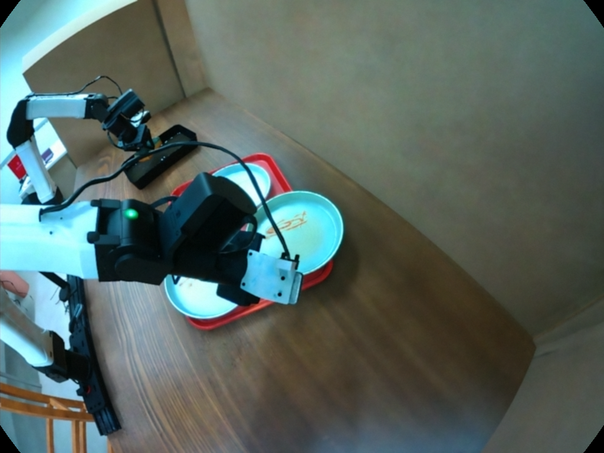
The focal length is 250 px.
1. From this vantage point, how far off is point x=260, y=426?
30.4 centimeters
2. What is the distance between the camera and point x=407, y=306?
39.9 centimeters
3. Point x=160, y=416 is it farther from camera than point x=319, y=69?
nope
